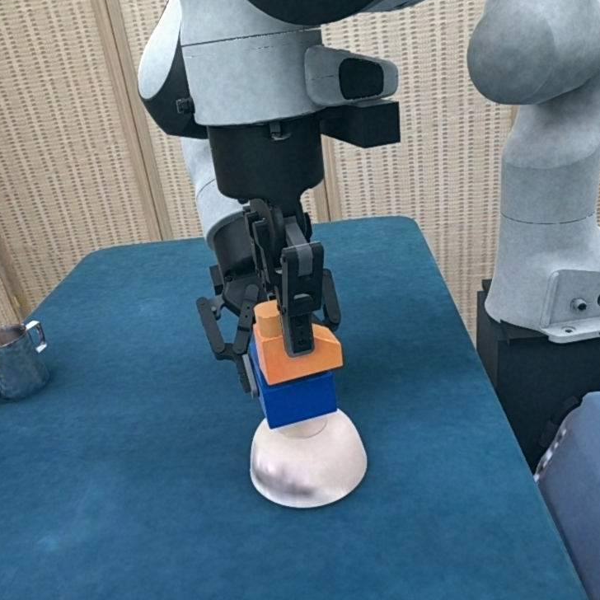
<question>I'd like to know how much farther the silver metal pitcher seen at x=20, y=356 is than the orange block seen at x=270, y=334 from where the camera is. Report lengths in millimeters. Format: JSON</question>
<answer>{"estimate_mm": 306}</answer>
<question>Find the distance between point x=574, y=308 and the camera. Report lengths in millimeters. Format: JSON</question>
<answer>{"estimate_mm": 690}</answer>
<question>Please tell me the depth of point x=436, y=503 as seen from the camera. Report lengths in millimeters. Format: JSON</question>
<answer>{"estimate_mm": 504}</answer>
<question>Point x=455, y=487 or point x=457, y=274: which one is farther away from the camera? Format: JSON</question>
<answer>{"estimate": "point x=457, y=274"}</answer>
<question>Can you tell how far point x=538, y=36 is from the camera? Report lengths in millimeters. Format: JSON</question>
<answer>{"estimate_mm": 526}</answer>
